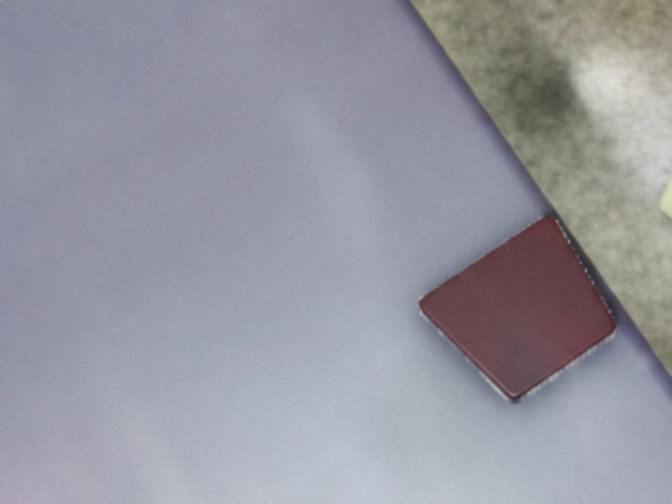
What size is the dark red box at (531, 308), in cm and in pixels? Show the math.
Real span ≈ 7.3 cm
Opposite edges: (462, 355), (586, 272)
Span in the image = √((586 − 462)² + (355 − 272)²) = 149 px
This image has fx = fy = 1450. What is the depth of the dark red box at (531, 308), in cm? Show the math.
Depth = focal length × real span / span in the image = 1450 × 7.3 / 149 = 71.0 cm
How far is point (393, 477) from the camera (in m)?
0.717
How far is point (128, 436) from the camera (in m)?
0.743
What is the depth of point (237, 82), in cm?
78.2
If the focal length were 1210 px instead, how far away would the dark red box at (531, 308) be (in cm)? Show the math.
Depth = focal length × real span / span in the image = 1210 × 7.3 / 149 = 59.3 cm
